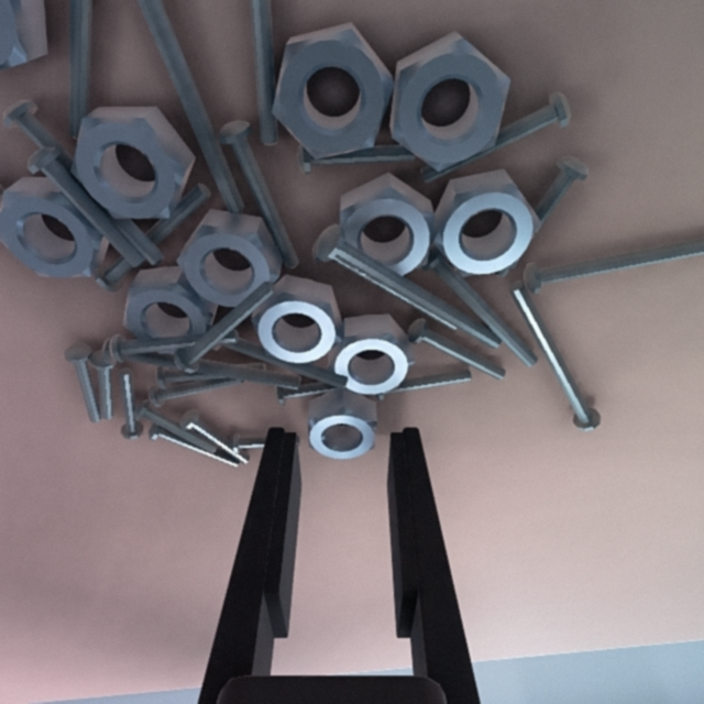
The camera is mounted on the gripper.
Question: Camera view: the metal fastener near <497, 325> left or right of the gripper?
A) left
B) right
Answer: B)

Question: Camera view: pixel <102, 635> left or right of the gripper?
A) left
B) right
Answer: A)

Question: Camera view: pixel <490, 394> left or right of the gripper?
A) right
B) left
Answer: A)

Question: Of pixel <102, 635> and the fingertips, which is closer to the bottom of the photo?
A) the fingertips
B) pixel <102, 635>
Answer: B)

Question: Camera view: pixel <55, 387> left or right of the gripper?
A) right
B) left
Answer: B)

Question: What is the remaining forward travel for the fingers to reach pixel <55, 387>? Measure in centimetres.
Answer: 1.1 cm.

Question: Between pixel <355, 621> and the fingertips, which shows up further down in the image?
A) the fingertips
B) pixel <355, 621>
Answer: B)

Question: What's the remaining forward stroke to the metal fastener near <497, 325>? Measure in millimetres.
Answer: 7 mm.

